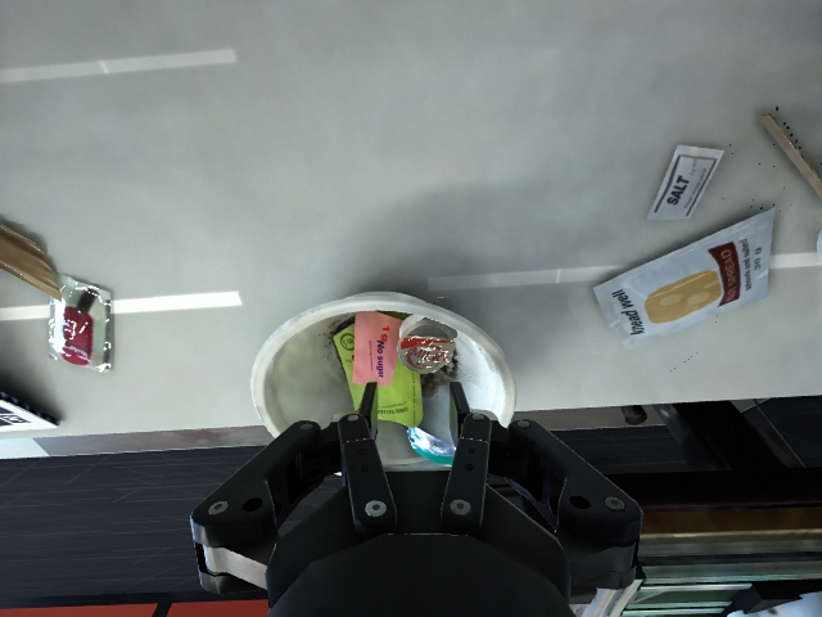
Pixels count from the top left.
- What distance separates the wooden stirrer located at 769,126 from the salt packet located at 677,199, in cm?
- Estimated: 4.8 cm.
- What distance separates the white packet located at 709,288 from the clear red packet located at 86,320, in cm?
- Estimated: 39.6 cm.
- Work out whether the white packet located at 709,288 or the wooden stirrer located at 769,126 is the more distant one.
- The more distant is the white packet.
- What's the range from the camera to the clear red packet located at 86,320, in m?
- It's roughly 0.249 m from the lens.
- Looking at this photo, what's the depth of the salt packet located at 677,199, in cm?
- 21.0 cm.
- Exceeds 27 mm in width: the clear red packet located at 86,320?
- Yes.
